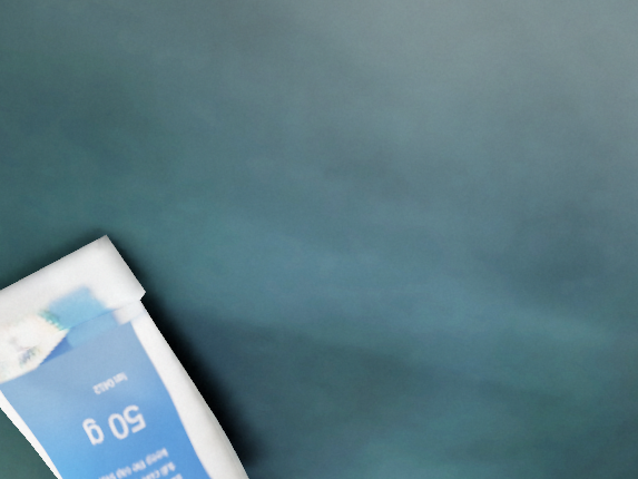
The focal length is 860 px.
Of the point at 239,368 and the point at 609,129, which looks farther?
the point at 239,368

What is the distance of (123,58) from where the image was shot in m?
0.154

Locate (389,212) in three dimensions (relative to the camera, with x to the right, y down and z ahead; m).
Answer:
(0.014, -0.005, 0.170)

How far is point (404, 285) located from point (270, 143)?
0.042 metres

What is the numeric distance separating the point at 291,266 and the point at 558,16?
0.232 feet

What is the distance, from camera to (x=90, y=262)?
0.170 metres

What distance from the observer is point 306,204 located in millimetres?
170

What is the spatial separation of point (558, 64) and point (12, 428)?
14.8cm

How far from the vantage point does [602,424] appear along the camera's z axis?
0.201 meters

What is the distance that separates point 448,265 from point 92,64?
7.9 centimetres

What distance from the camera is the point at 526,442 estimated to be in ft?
0.673

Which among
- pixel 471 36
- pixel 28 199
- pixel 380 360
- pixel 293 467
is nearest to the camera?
pixel 471 36

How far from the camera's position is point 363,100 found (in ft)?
0.516

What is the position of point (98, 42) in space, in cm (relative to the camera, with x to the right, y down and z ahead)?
(-3.8, -3.4, 15.3)

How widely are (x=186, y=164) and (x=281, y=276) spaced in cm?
3.1

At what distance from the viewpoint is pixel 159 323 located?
7.38 inches

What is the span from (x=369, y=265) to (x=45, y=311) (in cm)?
6.6

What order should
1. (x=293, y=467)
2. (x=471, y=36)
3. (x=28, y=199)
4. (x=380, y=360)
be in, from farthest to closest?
(x=293, y=467)
(x=380, y=360)
(x=28, y=199)
(x=471, y=36)

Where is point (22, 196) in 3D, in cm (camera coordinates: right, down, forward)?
(-5.8, -0.8, 17.0)

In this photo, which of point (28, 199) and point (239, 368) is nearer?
point (28, 199)

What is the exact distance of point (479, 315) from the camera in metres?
0.184

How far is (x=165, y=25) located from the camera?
0.494 feet

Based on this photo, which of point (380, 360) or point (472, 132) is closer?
point (472, 132)
